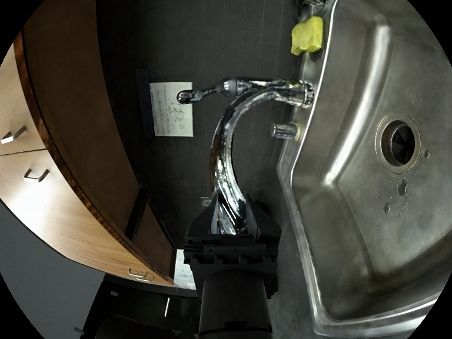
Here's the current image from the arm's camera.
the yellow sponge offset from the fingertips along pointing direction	79 mm
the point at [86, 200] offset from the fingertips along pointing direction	71 mm
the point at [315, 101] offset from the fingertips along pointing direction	127 mm
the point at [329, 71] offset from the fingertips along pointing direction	99 mm
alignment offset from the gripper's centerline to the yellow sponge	right by 154 mm, then up by 280 mm
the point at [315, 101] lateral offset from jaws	right by 173 mm
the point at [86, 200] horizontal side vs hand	left
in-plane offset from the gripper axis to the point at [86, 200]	left by 336 mm, then down by 63 mm
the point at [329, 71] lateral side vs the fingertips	right
